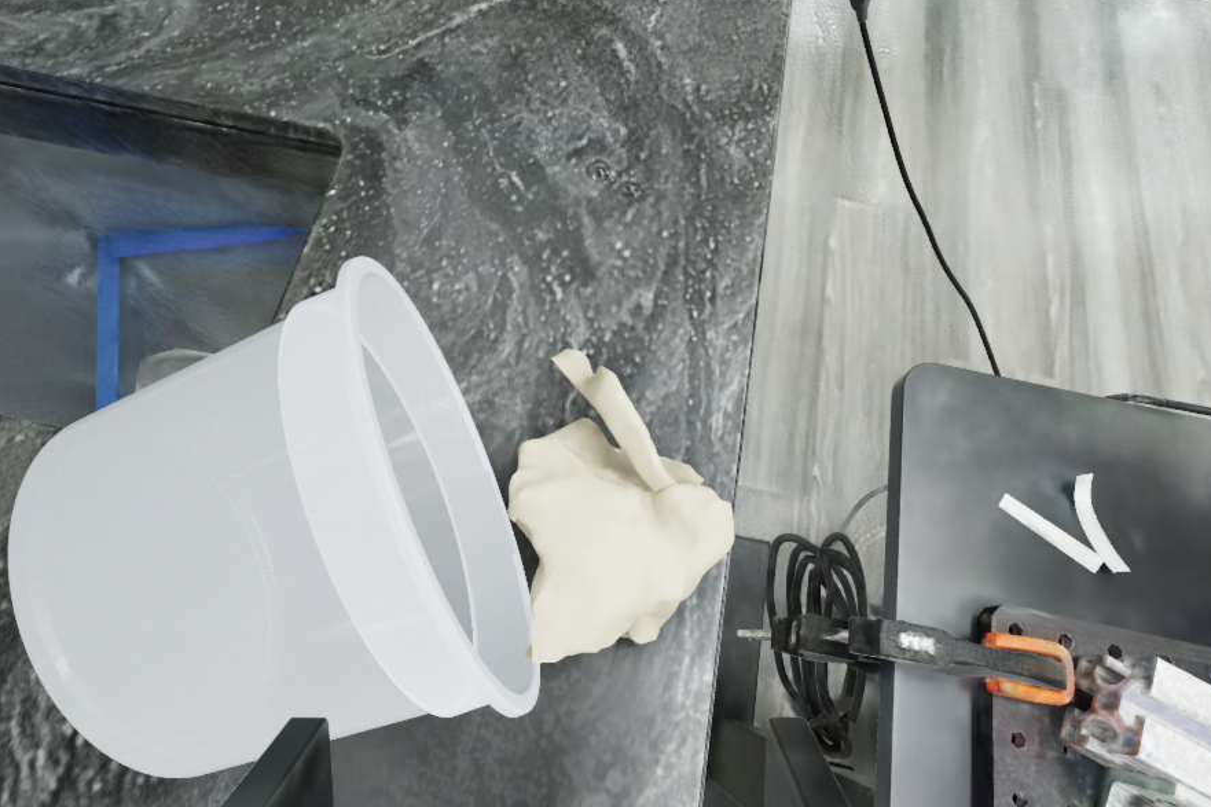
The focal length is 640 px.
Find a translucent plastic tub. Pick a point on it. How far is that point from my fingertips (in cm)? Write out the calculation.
Where the fingertips would meet: at (552, 725), depth ≈ 13.9 cm
Translucent plastic tub: at (210, 513), depth ≈ 11.5 cm
Forward = object depth - fingertip depth = 11.5 - 13.9 = -2.4 cm
Right of the fingertips ≈ -6.0 cm
Down from the fingertips ≈ -5.0 cm
Total distance = √(forward² + right² + down²) = √((-2.4)² + (-6.0)² + (-5.0)²) = 8.2 cm
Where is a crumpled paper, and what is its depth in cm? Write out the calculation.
Position in the image: (616, 529)
Edges: (603, 365), (634, 641)
Size in the image = √((634 - 603)² + (641 - 365)²) = 278 px
Actual size ≈ 8.5 cm
Depth = focal length × actual size / size in the image = 640 × 8.5 / 278 = 19.6 cm
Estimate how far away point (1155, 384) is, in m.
1.242
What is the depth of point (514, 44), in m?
0.292
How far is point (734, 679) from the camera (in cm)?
94.0
